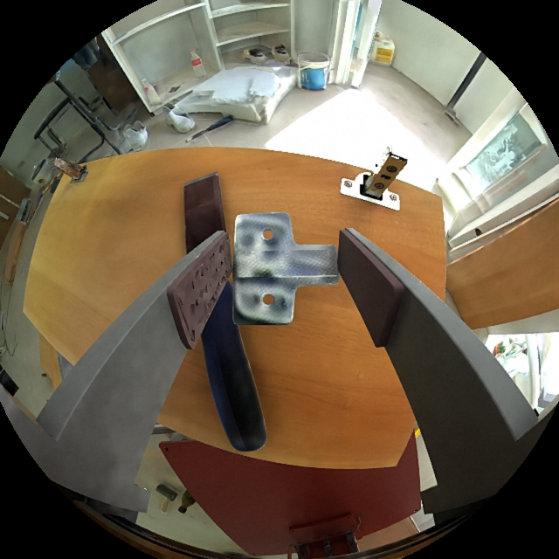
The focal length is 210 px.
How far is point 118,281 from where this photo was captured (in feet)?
0.573

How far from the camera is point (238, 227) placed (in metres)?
0.102

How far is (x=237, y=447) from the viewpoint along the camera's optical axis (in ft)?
0.362

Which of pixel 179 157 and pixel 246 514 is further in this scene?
pixel 246 514

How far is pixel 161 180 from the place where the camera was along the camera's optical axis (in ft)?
0.631

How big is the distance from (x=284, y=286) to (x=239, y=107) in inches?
38.35

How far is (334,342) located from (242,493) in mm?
479

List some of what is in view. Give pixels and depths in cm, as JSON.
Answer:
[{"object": "white shoe", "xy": [183, 122], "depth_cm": 74.1}, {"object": "paint bucket", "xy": [309, 77], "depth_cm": 74.4}, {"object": "hinge mounting plate", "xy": [255, 272], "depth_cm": 9.5}]

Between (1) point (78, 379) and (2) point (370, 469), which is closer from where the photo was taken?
(1) point (78, 379)

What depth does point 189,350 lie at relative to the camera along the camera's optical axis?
0.161m

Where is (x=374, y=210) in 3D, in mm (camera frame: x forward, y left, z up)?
(176, -89, 64)

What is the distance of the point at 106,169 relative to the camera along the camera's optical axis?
0.675 ft

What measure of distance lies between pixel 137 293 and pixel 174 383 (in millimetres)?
93

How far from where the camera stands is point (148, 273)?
0.572 ft

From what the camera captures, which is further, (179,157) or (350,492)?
(350,492)

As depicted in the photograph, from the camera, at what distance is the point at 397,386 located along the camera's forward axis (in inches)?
5.86

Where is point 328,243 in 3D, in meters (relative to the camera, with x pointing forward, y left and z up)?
(0.172, -0.042, 0.031)

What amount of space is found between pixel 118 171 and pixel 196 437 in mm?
333
